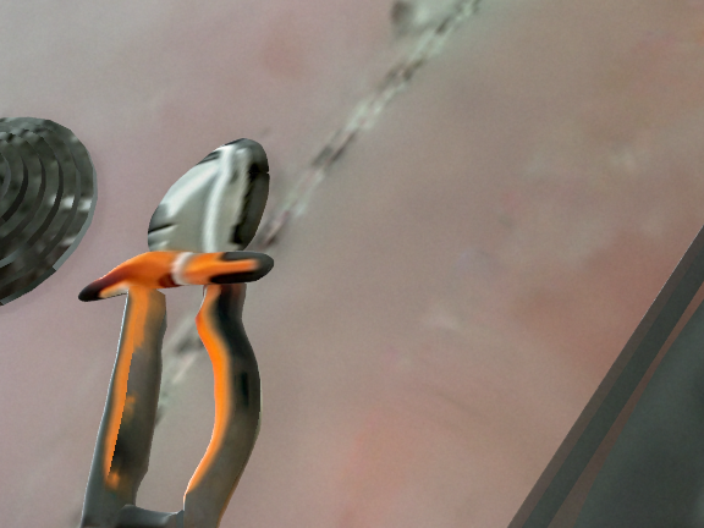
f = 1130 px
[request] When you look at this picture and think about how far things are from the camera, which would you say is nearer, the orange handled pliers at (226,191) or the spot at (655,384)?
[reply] Between the orange handled pliers at (226,191) and the spot at (655,384), the one more in the foreground is the spot at (655,384).
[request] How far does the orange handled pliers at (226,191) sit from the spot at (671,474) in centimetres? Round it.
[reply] The spot at (671,474) and the orange handled pliers at (226,191) sit about 25 cm from each other.
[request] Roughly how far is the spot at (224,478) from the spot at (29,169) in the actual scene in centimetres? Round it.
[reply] The distance separating the spot at (224,478) and the spot at (29,169) is roughly 20 cm.
